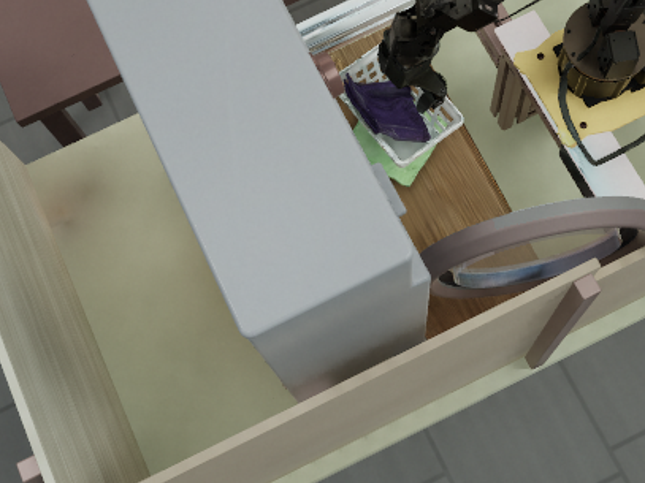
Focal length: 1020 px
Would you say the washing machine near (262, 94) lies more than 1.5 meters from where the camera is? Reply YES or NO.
NO
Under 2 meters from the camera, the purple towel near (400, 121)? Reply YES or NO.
YES
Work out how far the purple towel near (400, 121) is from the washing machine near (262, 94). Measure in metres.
0.5
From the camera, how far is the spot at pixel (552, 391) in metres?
2.0
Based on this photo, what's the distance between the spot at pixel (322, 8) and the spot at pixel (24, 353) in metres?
1.5
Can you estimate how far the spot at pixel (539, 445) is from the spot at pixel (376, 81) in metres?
1.0
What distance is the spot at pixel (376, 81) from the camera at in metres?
1.3
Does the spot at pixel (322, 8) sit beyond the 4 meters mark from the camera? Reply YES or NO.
NO
